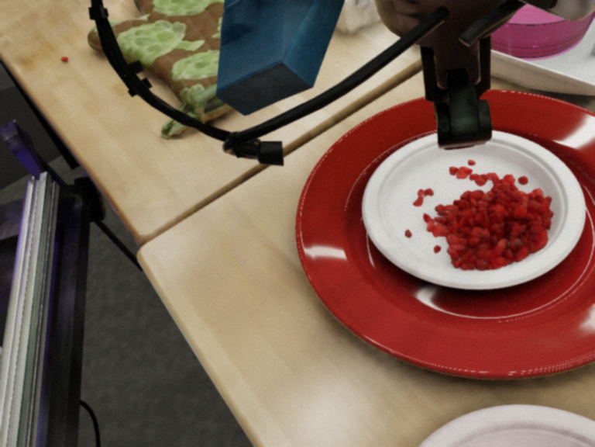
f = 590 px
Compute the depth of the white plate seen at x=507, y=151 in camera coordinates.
454 millimetres.
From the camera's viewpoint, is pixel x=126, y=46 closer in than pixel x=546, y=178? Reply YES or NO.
NO.
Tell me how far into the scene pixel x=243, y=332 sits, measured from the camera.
412 millimetres.
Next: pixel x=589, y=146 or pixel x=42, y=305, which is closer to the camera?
Pixel x=589, y=146.
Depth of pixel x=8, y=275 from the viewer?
674 millimetres.
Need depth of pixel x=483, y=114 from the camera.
293 millimetres.
